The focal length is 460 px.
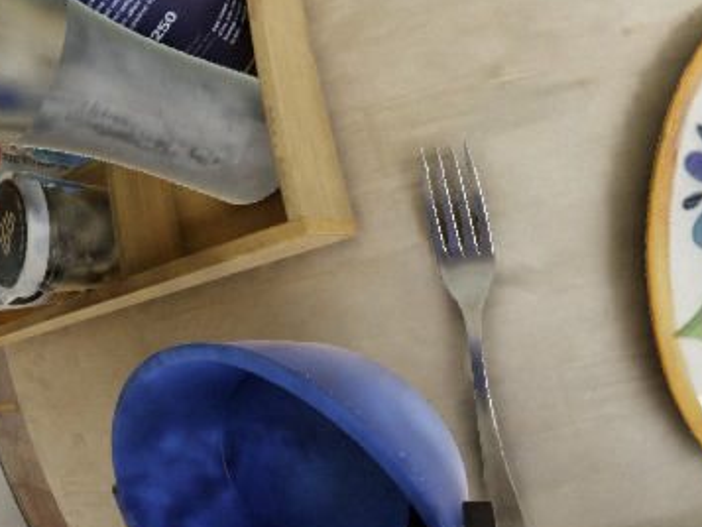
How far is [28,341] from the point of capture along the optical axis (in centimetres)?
31.3

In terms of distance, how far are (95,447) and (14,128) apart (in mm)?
282

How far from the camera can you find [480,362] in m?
0.18

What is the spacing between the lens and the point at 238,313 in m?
0.23

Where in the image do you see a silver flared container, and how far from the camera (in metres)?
(120, 111), 0.118 metres

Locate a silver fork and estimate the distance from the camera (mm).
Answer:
[472, 292], 186 mm

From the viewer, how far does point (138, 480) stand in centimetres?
12.9

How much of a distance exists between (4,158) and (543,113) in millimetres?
275

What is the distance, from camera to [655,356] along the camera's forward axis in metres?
0.17

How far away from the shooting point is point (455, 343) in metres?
0.20

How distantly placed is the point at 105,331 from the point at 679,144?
333mm

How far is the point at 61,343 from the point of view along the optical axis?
0.965 feet

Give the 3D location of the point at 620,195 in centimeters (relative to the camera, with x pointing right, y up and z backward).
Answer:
(11.3, 2.7, -16.7)

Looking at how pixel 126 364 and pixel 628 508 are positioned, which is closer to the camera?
pixel 628 508

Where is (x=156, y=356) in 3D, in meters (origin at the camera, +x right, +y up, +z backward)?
(-0.049, -0.024, -0.107)

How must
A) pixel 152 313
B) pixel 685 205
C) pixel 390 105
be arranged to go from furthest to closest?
pixel 152 313
pixel 390 105
pixel 685 205

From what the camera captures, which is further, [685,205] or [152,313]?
[152,313]

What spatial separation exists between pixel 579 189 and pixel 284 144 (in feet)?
0.40

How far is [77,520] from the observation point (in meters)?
0.32
